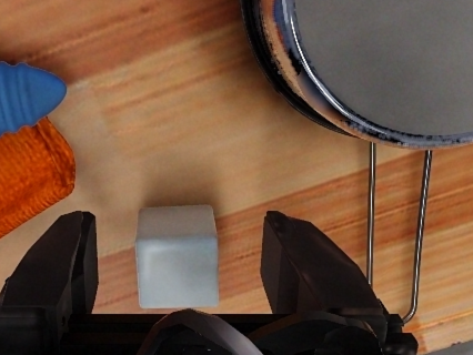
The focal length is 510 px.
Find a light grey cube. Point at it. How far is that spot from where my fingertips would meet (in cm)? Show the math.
Where the fingertips would meet: pixel (179, 245), depth ≈ 15.5 cm
Light grey cube: pixel (174, 266), depth ≈ 15.2 cm
Ahead = object depth − fingertip depth = 15.2 − 15.5 = -0.3 cm
Right of the fingertips ≈ -0.2 cm
Down from the fingertips ≈ 0.6 cm
Total distance = √(ahead² + right² + down²) = √((-0.3)² + (-0.2)² + 0.6²) = 0.7 cm
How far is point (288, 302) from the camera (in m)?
0.124
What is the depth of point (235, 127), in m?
0.164
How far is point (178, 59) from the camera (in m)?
0.157
